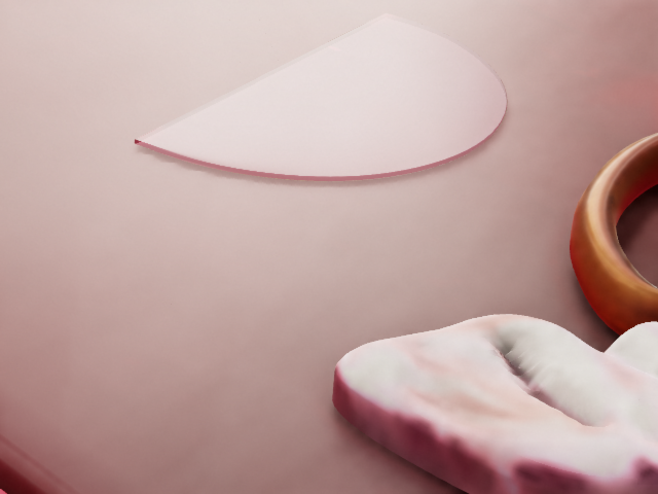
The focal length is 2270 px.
Depth to the point at (287, 426), please.
Answer:
about 0.398 m
Where along the depth axis is the clear protractor at (294, 130), counting from the camera?
Answer:
about 0.502 m
The clear protractor at (294, 130) is how far from the point at (194, 479)?
Answer:
about 0.137 m
What depth would a depth sensor at the camera report for the point at (499, 460)?
Answer:
about 0.377 m
